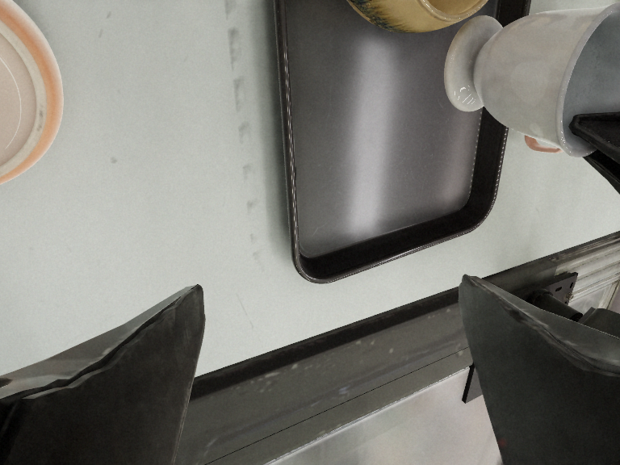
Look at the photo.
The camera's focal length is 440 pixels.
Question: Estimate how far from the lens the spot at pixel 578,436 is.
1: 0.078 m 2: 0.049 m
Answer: 1: 0.078 m

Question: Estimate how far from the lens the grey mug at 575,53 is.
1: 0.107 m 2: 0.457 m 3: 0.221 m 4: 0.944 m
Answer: 3: 0.221 m

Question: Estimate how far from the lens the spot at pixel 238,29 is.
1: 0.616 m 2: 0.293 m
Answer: 2: 0.293 m

